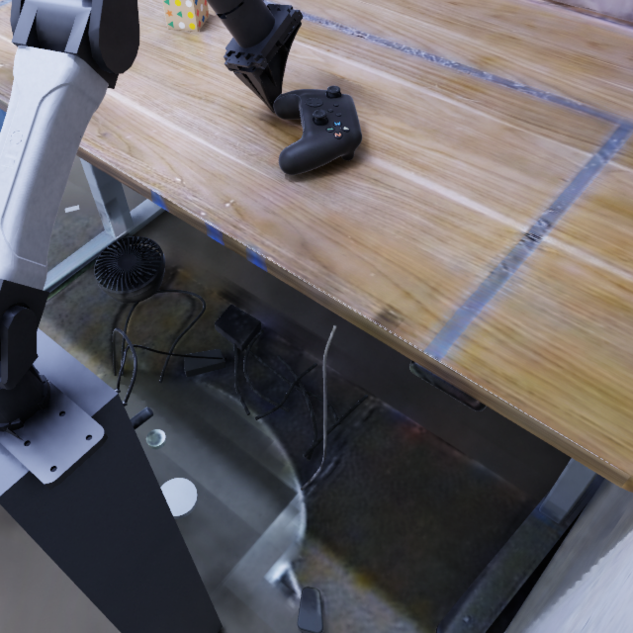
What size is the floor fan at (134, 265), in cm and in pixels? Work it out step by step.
Actual span ≈ 20.6 cm
Opposite edges: (106, 294), (157, 244)
Span in the image = √((157 − 106)² + (294 − 244)²) = 71 px
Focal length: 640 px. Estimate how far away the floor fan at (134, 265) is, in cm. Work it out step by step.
Depth = focal length × actual span ÷ span in the image = 640 × 20.6 ÷ 71 = 185.7 cm
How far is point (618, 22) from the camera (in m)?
1.024
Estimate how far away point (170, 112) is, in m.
0.926
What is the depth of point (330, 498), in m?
1.451
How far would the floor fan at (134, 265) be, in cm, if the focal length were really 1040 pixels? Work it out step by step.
Depth = focal length × actual span ÷ span in the image = 1040 × 20.6 ÷ 71 = 301.7 cm
